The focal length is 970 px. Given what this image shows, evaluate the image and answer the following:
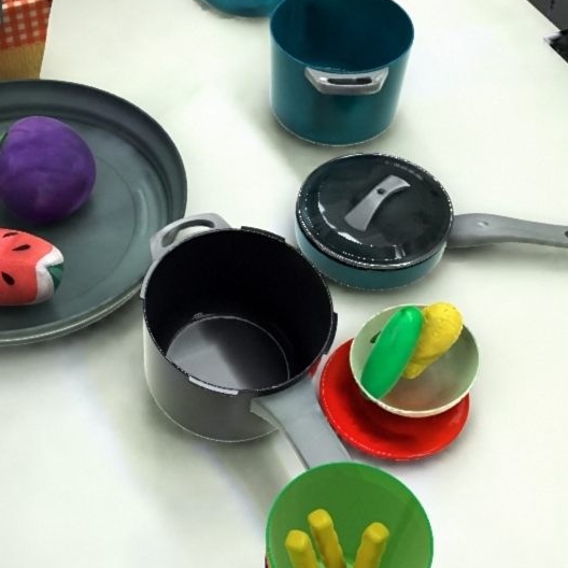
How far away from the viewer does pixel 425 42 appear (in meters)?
0.876

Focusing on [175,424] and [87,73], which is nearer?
[175,424]

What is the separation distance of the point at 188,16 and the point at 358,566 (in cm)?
56.1

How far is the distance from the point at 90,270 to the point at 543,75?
438 mm

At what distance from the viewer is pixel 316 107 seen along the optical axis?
74.9 centimetres

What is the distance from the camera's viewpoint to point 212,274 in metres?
0.635

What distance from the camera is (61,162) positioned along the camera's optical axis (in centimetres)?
67.6

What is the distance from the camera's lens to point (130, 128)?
0.756 metres

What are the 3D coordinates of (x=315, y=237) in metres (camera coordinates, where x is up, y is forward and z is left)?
(0.033, 0.680, -0.022)

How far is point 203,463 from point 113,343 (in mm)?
110

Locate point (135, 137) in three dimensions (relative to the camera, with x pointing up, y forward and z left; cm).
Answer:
(11.5, 75.5, 11.7)

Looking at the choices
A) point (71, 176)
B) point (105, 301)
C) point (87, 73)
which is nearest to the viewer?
point (105, 301)

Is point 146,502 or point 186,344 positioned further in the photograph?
point 186,344

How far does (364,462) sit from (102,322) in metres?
0.203

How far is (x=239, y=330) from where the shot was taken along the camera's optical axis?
0.655 metres

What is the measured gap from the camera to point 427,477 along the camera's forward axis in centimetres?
60.4

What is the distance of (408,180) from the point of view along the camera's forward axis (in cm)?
71.2
